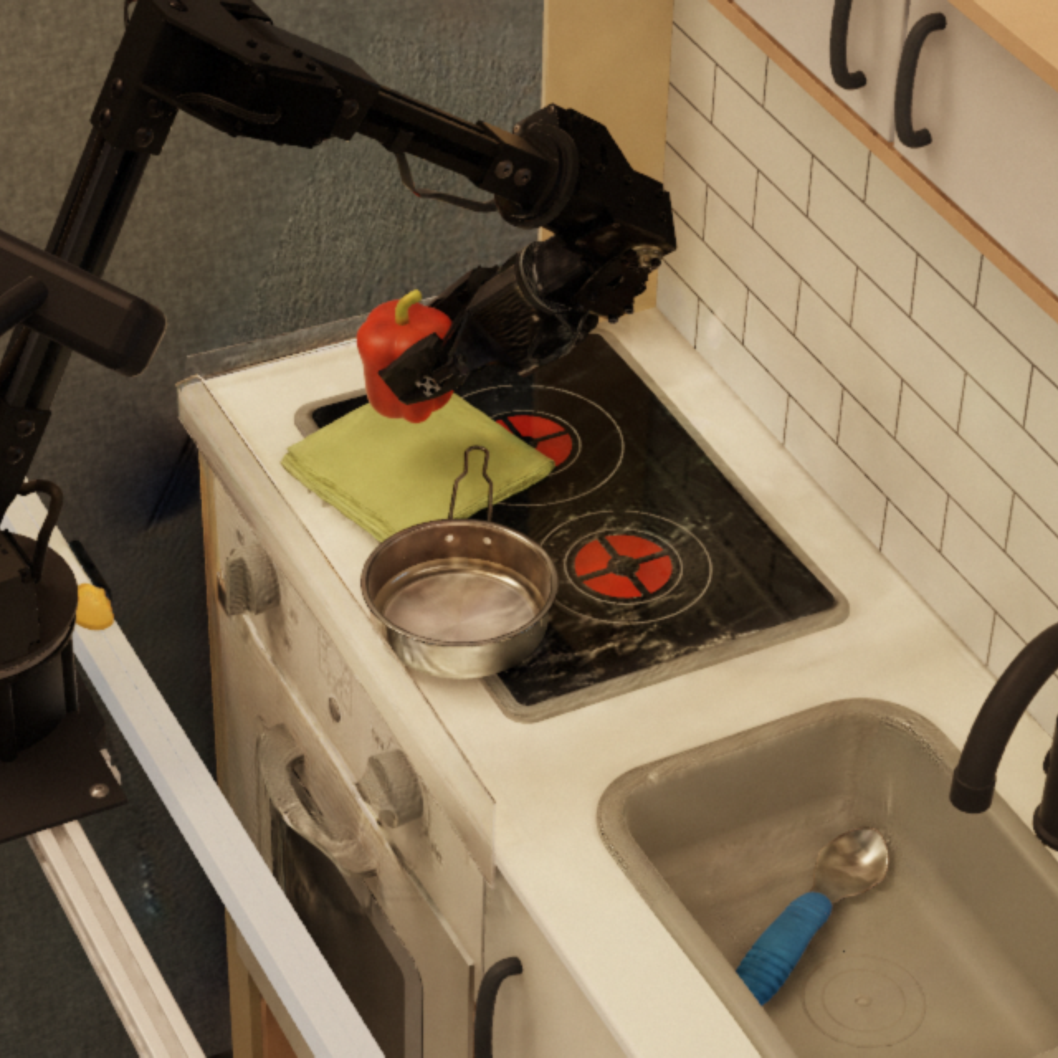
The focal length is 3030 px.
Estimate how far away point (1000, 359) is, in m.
1.416
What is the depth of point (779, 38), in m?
1.395
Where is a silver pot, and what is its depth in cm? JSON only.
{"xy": [458, 569], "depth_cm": 154.9}
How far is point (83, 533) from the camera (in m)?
1.884
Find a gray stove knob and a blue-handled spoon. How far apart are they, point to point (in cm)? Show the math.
Gray stove knob: pixel (382, 787), depth ≈ 150.3 cm
Blue-handled spoon: pixel (847, 858), depth ≈ 149.1 cm
Gap across the image ≈ 23.2 cm
Depth gap = 150.3 − 149.1 = 1.2 cm
Total distance = √(gap across the image² + depth gap²) = √(23.2² + 1.2²) = 23.2 cm
